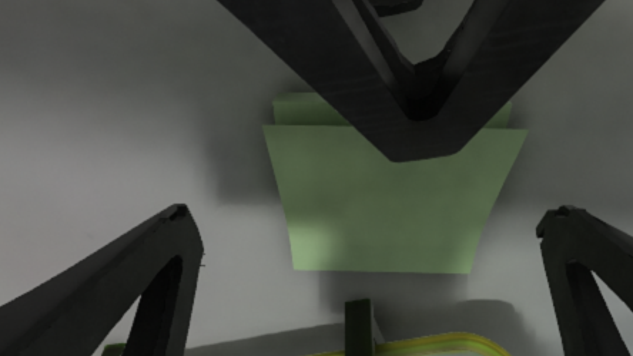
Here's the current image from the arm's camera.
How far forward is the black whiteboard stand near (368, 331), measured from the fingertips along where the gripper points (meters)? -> 0.014
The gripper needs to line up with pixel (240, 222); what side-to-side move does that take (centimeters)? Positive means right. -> -5.3
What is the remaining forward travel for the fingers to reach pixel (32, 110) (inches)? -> 2.0
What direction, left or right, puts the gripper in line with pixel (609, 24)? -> right
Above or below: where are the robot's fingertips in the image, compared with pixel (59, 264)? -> above
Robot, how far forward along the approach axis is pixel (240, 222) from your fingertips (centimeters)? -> 4.0
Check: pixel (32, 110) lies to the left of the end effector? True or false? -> true
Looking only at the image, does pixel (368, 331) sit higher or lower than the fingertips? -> lower
